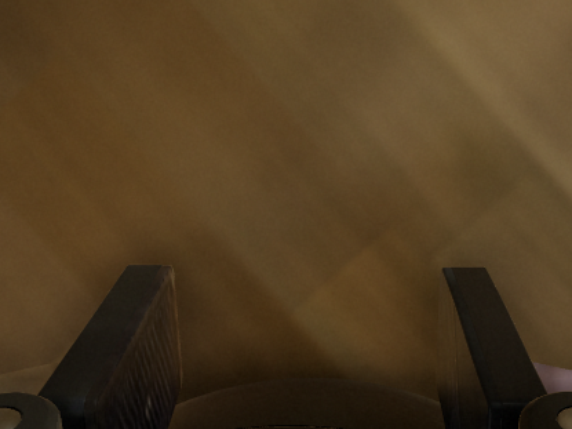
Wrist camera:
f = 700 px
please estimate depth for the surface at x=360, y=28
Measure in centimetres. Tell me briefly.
Depth: 12.9 cm.
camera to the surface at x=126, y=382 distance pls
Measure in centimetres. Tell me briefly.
Depth: 8.5 cm.
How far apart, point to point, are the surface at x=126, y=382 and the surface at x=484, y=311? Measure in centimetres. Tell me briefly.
Just about 4.6 cm.
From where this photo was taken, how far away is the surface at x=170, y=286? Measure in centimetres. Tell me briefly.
I'd say 10.7 cm.
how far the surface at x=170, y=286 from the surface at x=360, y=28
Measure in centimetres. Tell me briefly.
Estimated: 5.9 cm.
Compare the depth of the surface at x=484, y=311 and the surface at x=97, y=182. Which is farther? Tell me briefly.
The surface at x=97, y=182 is farther.
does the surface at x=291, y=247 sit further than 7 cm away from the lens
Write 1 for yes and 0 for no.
1
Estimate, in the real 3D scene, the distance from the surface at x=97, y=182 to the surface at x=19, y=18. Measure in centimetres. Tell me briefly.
Close to 3.5 cm.
